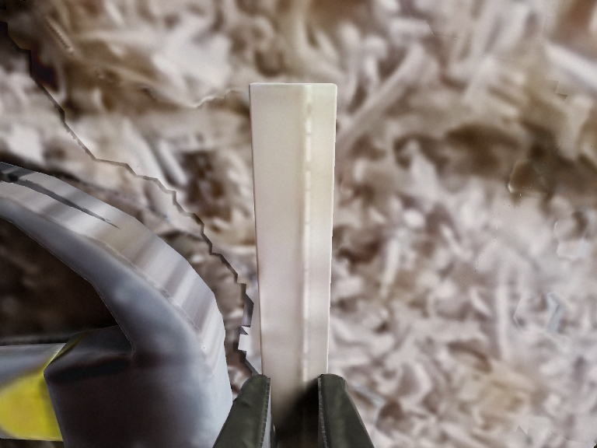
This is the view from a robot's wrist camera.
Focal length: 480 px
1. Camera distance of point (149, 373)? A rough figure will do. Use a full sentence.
The estimated depth of point (149, 373) from the camera is 13 centimetres.
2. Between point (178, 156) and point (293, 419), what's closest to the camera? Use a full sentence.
Depth-wise, of point (178, 156) and point (293, 419), the nearer is point (293, 419).
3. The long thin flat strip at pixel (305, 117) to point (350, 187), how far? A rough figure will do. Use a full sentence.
A string stretched from the long thin flat strip at pixel (305, 117) to point (350, 187) would measure 6 centimetres.
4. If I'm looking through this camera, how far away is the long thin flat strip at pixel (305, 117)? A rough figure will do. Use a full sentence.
The range from the camera to the long thin flat strip at pixel (305, 117) is 8 centimetres.
